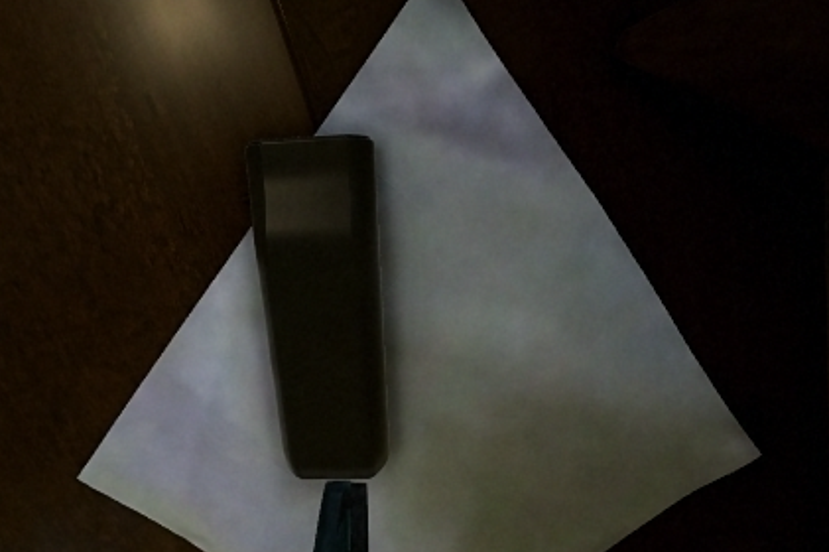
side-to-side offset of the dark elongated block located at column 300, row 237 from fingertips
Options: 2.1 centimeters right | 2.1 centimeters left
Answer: 2.1 centimeters left
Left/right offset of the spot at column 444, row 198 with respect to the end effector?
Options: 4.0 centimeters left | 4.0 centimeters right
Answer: 4.0 centimeters right
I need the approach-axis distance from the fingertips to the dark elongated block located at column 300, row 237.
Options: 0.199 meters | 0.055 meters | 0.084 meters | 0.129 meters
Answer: 0.055 meters
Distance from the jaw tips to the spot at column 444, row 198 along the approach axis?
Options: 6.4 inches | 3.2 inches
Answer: 3.2 inches
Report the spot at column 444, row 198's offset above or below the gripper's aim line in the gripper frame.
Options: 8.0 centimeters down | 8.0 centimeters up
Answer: 8.0 centimeters up
